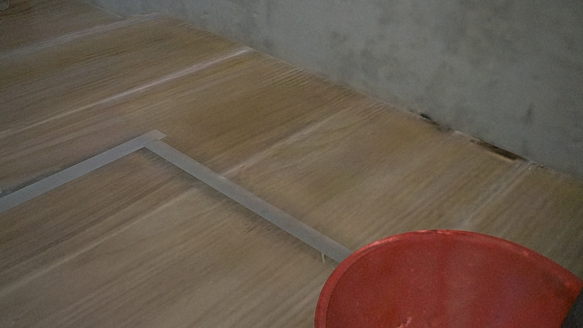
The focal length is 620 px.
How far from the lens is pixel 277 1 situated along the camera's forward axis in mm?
695

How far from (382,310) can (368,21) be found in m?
0.349

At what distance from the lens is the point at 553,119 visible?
21.09 inches

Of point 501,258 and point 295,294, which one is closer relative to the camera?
point 501,258

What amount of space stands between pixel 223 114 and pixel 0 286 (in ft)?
0.869

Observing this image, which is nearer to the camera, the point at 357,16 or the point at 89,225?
the point at 89,225

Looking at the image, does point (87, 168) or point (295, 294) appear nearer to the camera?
point (295, 294)

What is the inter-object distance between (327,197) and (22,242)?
22.2cm

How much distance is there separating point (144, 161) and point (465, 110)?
29.9 cm

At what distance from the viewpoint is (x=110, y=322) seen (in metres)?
0.370

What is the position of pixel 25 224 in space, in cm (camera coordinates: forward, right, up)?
(44.0, -18.7, -4.3)

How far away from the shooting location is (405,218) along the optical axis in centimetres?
47.3

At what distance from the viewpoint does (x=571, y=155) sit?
53.7 cm

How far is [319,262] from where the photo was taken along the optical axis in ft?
1.395

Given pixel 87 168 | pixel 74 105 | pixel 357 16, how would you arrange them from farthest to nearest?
pixel 357 16 > pixel 74 105 > pixel 87 168

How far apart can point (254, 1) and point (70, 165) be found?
315 mm

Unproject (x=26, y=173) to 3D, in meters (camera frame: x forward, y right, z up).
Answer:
(0.491, -0.208, -0.008)

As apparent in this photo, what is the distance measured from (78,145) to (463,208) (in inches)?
12.69

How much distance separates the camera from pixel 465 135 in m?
0.587

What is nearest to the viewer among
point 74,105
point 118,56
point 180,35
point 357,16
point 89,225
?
point 89,225

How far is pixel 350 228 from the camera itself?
45.9cm

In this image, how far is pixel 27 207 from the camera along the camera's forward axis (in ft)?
1.496

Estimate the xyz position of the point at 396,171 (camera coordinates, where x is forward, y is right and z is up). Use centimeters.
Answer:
(52.7, 8.9, -0.6)
